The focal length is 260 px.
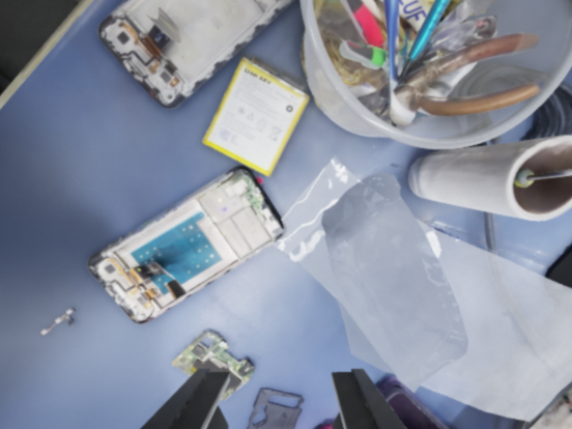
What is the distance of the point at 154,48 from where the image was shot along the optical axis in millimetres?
194

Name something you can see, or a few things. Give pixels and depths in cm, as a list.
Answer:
- translucent grey bag (385, 251): 21.0 cm
- yellow edged phone battery (267, 105): 20.9 cm
- green circuit board (205, 361): 24.6 cm

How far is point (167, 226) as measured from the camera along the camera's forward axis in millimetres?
223

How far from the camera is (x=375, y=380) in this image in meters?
0.271

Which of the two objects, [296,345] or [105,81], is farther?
[296,345]

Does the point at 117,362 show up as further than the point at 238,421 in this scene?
No

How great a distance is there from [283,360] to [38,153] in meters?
0.267

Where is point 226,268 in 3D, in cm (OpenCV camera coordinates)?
(-5.0, 4.7, 23.0)

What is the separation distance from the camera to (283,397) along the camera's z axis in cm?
26.4

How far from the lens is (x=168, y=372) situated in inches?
9.79

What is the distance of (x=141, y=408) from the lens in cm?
25.2

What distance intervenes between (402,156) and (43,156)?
291 mm

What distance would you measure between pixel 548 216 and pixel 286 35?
0.698ft

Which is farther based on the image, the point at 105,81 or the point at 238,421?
the point at 238,421

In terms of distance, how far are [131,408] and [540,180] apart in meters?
0.374

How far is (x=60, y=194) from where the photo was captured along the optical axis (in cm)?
21.5

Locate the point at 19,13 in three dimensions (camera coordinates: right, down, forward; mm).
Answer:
(-489, -370, 509)

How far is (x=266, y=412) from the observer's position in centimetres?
26.2
